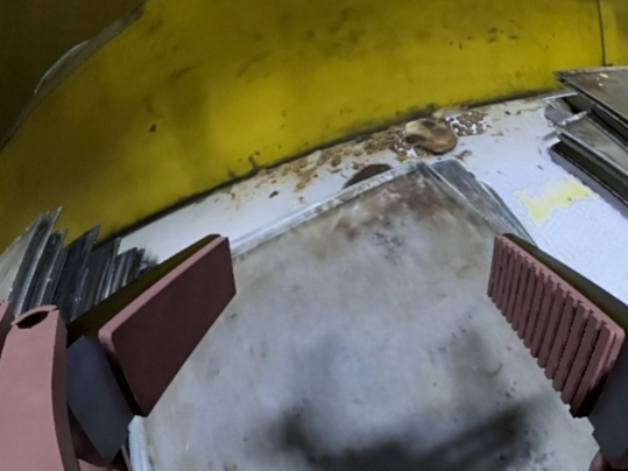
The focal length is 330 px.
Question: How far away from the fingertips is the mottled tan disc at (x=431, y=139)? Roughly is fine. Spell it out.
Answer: Thirty-five centimetres.

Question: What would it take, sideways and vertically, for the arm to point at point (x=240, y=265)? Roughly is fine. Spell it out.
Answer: Left ten centimetres; down six centimetres.

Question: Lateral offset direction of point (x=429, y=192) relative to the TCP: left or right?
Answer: Right.

